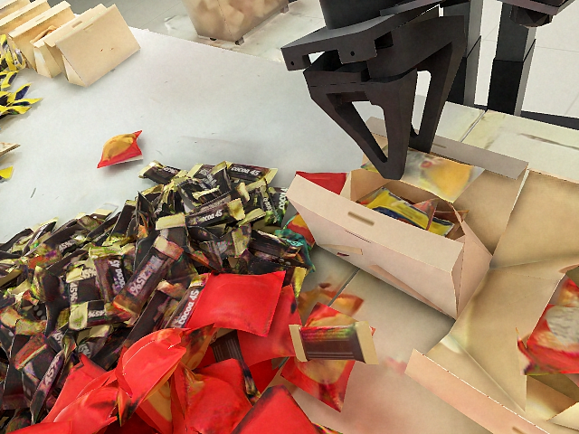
**Of the yellow cream packet @ (445,182) and the beige box @ (100,21), which sits deeper in the scene?**
the beige box

**depth from camera for the spot at pixel (569,334)
I need it in millimetres.**
236 millimetres

**Which is the far one, the spot at pixel (52,430) or the spot at pixel (200,48)?**
the spot at pixel (200,48)

**I want to know how far the beige box @ (100,21) is from the yellow cream packet @ (445,182). I need it in millimetres.**
685 millimetres

**How much distance separates the camera from the spot at pixel (513,6)? I need it in millimetres.**
183 millimetres

**What depth would a depth sensor at the camera report for the spot at pixel (520,388)? I need it in millimetres.**
225 millimetres

**Tell me the distance between the camera and the spot at pixel (45,346). I need it in millimetres.**
309 millimetres

**Is the spot at pixel (345,76) more than 90 millimetres from where the picture was taken? Write 1 for yes and 0 for no.**
1

